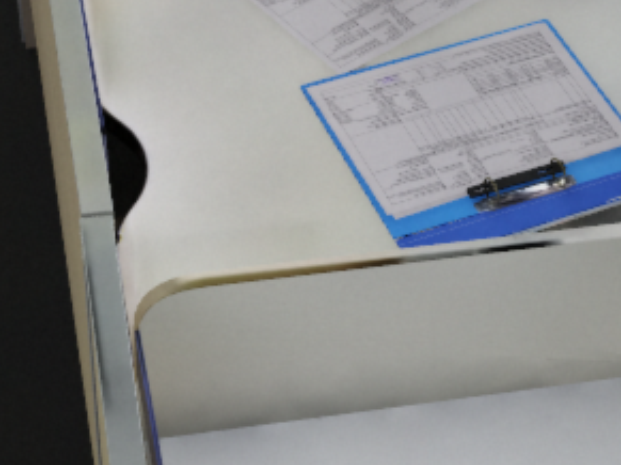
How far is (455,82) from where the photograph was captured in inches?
87.90

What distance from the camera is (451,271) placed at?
1793mm

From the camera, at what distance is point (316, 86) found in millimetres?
2220

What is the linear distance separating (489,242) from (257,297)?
21.6cm

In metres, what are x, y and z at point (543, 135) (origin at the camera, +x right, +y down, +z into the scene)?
(0.254, -0.106, 2.179)

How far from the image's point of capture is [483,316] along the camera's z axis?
1.850 m

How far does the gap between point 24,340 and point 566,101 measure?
1040 mm

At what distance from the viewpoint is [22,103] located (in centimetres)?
326.1

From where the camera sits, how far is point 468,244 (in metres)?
1.790

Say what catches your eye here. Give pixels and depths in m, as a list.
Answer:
- white desk divider [568,331]: 1.893 m
- white printed form [440,97]: 2.215 m
- blue ring binder [523,190]: 2.123 m

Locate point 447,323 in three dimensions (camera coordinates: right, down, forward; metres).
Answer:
(0.127, 0.084, 1.846)

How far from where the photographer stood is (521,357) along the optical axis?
1908 millimetres

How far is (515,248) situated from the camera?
1.789 m
